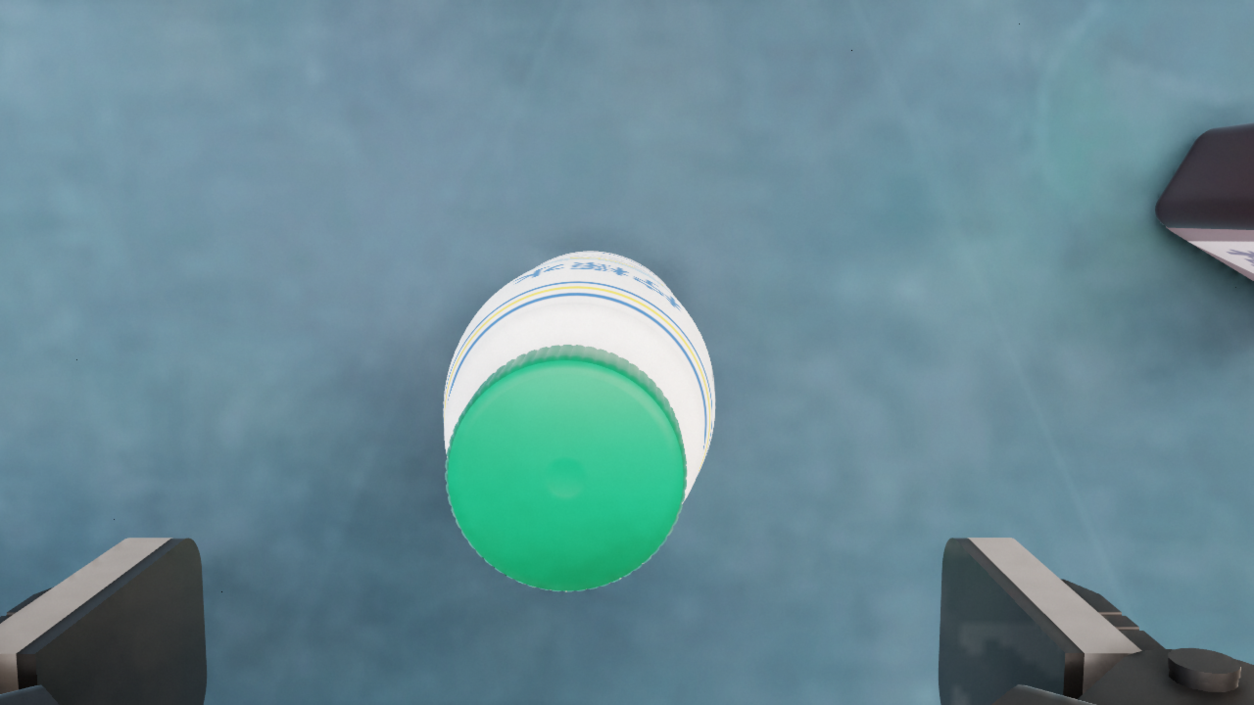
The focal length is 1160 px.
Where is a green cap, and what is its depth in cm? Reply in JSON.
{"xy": [548, 473], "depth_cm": 19.7}
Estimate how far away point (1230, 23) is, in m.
0.38
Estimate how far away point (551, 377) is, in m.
0.20
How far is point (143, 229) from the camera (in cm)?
38.2
